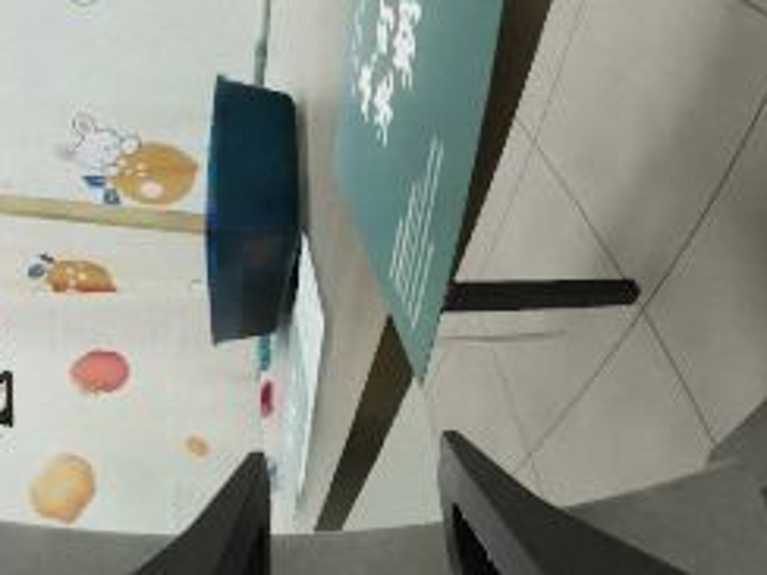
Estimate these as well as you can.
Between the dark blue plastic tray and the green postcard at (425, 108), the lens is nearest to the green postcard.
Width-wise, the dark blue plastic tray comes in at 6.4 centimetres.
